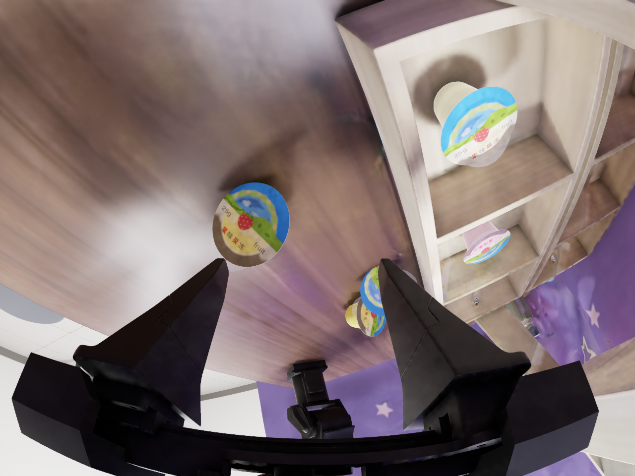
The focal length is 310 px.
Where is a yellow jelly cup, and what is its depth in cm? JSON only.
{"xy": [244, 214], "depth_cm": 17.3}
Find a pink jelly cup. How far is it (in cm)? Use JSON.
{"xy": [485, 238], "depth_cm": 22.7}
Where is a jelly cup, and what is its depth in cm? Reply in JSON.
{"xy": [489, 114], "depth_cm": 12.7}
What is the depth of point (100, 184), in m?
0.149
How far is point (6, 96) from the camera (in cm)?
8.6
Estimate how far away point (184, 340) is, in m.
0.098
